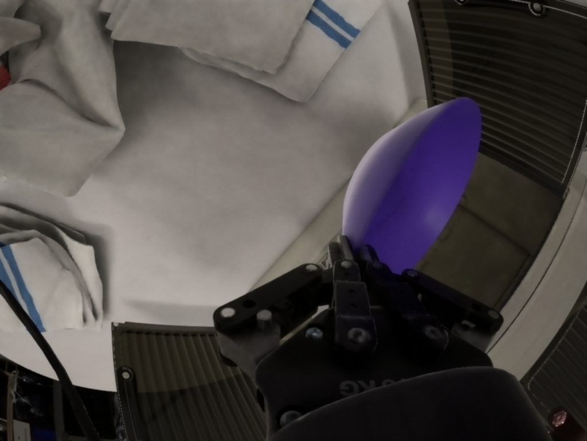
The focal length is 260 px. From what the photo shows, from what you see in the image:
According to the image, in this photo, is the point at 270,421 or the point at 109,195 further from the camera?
the point at 109,195

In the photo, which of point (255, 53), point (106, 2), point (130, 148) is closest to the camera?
point (106, 2)

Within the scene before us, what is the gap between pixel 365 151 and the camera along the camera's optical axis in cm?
33.2

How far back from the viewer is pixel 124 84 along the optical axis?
0.158 m

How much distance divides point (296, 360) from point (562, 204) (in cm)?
30.7

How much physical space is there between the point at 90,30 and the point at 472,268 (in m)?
0.624

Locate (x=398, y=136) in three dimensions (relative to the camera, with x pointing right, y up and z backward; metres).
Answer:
(0.063, 0.050, -0.139)

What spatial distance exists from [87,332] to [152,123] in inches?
11.83

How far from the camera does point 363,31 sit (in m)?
0.231

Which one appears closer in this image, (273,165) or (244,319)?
(244,319)

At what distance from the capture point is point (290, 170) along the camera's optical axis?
0.953ft

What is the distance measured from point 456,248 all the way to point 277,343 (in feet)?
1.700

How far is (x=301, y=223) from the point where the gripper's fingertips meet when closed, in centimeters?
17.7

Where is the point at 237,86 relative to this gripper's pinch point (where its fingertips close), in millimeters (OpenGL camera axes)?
(-88, 143, -40)

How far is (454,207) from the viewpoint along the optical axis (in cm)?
26.1

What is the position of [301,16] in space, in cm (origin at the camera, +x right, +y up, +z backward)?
(0.7, 16.1, -15.7)

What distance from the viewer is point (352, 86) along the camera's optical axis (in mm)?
267

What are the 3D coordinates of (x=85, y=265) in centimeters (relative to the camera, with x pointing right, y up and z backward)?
(-20.5, -4.4, -19.0)

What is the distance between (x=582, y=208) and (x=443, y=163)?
17.2 cm

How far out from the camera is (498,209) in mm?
362

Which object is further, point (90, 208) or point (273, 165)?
point (273, 165)

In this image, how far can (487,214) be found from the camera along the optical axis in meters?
0.412

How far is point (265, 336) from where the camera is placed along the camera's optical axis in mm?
84

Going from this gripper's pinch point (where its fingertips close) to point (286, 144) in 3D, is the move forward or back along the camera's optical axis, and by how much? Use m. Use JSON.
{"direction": "forward", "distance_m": 0.099}

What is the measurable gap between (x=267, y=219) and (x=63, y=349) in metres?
0.381

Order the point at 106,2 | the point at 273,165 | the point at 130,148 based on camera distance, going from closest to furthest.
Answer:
the point at 106,2 < the point at 130,148 < the point at 273,165

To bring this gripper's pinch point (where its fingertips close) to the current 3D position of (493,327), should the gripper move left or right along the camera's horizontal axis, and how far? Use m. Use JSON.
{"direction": "right", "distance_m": 0.048}
